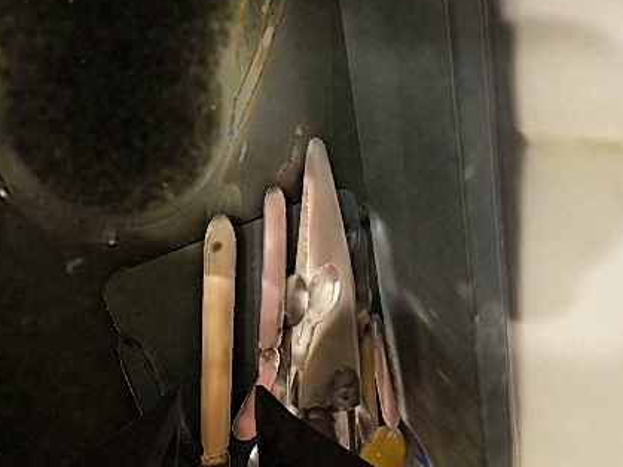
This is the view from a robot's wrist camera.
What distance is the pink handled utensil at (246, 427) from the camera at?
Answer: 245mm
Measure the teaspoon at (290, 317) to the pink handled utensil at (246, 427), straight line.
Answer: 79mm
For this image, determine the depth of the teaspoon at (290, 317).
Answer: 238mm
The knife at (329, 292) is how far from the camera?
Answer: 240mm
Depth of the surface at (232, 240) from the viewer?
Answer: 196mm
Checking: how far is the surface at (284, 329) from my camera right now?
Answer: 240mm
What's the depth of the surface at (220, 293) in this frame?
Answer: 201mm
